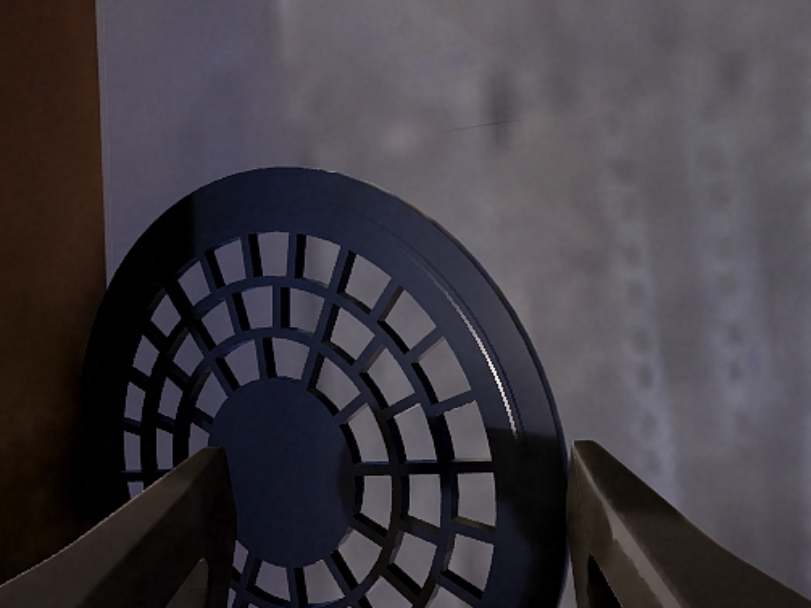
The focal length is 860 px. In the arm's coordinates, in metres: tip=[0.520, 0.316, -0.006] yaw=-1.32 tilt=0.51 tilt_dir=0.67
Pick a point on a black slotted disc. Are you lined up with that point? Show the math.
Black slotted disc: pixel (289, 473)
Going straight down, the gripper lands at: (467, 413)
Gap right in the image: about -0.023 m
Gap up in the image: about -0.004 m
Image right, in the arm's axes = (cos(yaw), sin(yaw)) = (cos(-1.32), sin(-1.32)) = (0.248, -0.969)
Image up, in the arm's axes = (-sin(yaw), cos(yaw)) = (0.969, 0.248)
Move = gap right * image right + gap up * image up = -0.023 * (0.248, -0.969) + (-0.004) * (0.969, 0.248) = (-0.010, 0.021) m
New position = tip + move = (0.520, 0.316) + (-0.010, 0.021) = (0.510, 0.337) m
Distance to move = sqrt((-0.010)^2 + 0.021^2) = 0.023 m
Lined up (within 0.02 m)? 0.023 >= 0.02, so no
